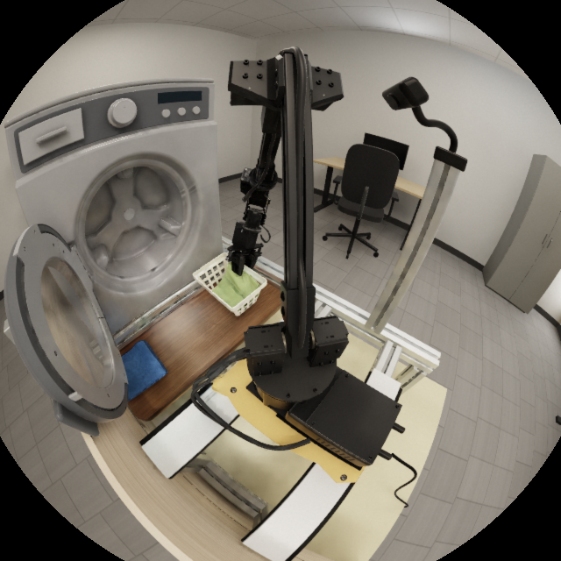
i need the depth for the washing machine soap drawer @ (79, 131)
A: 347 mm
B: 159 mm
C: 34 mm
D: 73 mm
=> B
Identify whichever of the spot at (183, 185) and the washing machine dial @ (122, 118) lies farther from the camera.
A: the spot at (183, 185)
B: the washing machine dial @ (122, 118)
=> A
Along the viewing direction, how far away is the white basket @ (252, 272)?
A: 296 mm
B: 117 mm
C: 186 mm
D: 471 mm
=> D
What depth would a depth sensor at the camera report for the washing machine door @ (66, 361)?
A: 354 mm
B: 114 mm
C: 201 mm
D: 624 mm
=> B
Which one's nearer, the spot at (332, 385) or the spot at (167, 348)?
A: the spot at (332, 385)
B: the spot at (167, 348)
=> A
Please report the distance between the lens and the spot at (227, 314).
A: 254 mm
B: 473 mm
=> B
Let me know the depth of the spot at (280, 236).
A: 1207 mm
B: 614 mm
C: 4659 mm
D: 2372 mm
=> D
